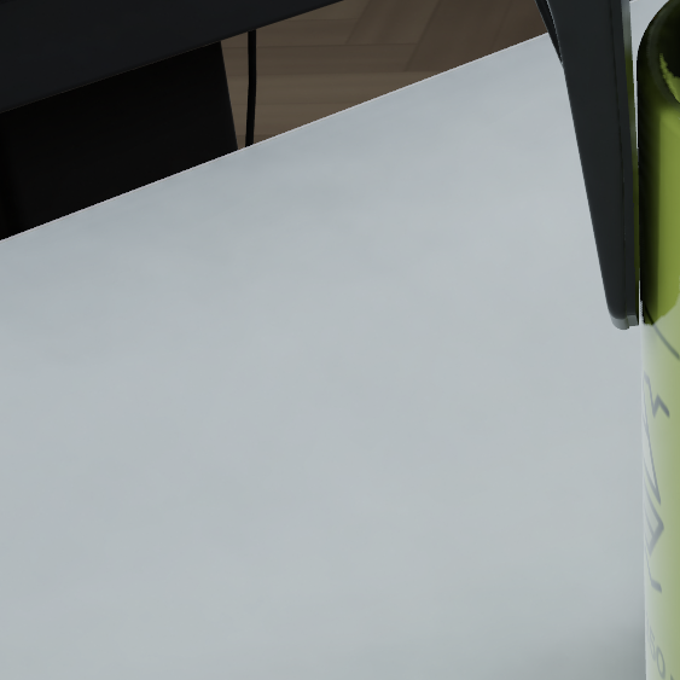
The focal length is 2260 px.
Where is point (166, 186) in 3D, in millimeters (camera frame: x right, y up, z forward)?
(-38, 33, 499)

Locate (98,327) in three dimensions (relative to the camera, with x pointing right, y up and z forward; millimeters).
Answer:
(-46, 2, 439)

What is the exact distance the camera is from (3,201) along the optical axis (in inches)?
25.96

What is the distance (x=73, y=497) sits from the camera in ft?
1.253

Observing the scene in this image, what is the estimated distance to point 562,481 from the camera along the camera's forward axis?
366 mm

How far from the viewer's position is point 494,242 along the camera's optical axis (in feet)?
1.484

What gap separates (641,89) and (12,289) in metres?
0.237

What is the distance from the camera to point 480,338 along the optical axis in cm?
41.5

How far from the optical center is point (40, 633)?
0.346 meters

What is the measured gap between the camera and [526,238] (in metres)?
0.452

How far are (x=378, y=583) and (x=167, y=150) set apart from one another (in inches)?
14.04

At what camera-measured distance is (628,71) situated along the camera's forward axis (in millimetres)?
246

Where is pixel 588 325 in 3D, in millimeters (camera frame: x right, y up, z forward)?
(46, 3, 415)

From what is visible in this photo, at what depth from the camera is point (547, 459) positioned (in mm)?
373

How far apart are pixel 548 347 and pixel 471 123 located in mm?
113
